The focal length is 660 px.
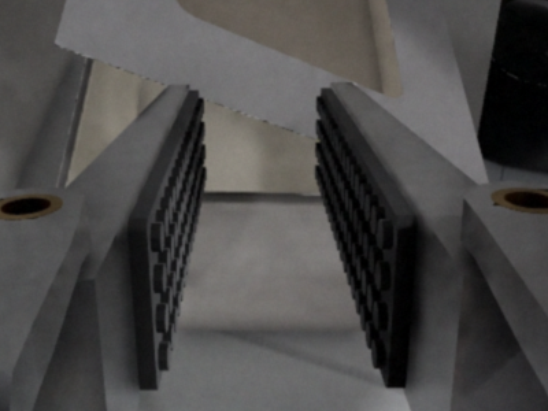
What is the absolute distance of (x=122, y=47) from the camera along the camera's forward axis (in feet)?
0.46

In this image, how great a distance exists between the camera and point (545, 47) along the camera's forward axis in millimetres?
1266

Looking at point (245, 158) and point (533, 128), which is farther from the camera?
point (533, 128)

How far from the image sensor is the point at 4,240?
46 millimetres

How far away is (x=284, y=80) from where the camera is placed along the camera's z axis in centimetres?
16.4

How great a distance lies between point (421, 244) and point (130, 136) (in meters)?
0.05

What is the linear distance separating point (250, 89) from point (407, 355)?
0.319 ft

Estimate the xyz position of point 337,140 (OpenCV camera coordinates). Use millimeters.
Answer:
(10, -10, 101)

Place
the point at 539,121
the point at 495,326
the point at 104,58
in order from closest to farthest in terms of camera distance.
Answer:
the point at 495,326, the point at 104,58, the point at 539,121

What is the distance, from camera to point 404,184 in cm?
7.3

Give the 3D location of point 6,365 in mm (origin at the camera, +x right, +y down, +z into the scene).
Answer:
(-13, 8, 32)

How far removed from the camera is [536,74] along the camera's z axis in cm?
123.6

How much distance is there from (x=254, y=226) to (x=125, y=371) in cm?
12.8

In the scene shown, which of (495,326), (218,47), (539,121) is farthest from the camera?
(539,121)

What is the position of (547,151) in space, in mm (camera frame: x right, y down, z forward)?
(537, -108, 1324)

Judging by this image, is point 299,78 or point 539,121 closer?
point 299,78

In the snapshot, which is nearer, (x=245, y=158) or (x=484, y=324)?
(x=484, y=324)

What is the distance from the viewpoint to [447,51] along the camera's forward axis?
215 mm

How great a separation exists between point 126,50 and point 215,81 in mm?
22

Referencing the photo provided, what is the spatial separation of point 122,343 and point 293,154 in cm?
23.7

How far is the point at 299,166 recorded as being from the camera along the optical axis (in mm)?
292

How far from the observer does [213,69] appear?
153mm

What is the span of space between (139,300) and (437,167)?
1.49 inches
